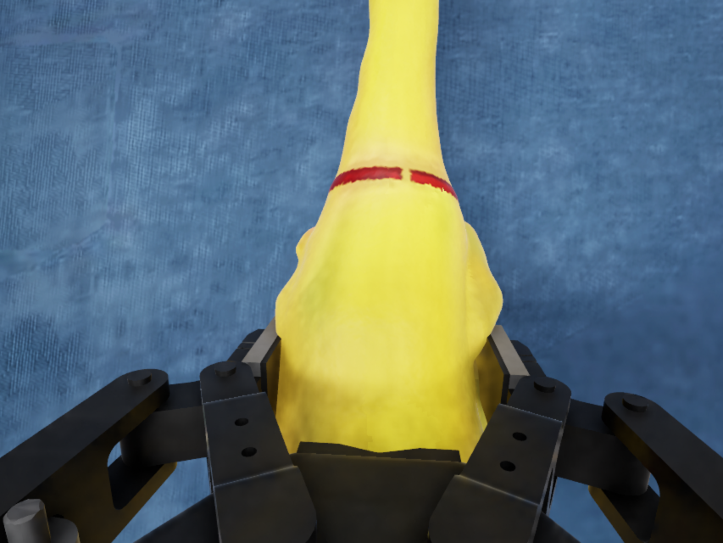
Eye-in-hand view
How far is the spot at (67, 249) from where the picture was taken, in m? The camera is separated from the spot at (67, 249) by 0.256 m.
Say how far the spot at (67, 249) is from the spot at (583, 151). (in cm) Going straight from the spot at (67, 249) to the spot at (583, 151) covers 28.7 cm.
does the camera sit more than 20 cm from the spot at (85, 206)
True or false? True.
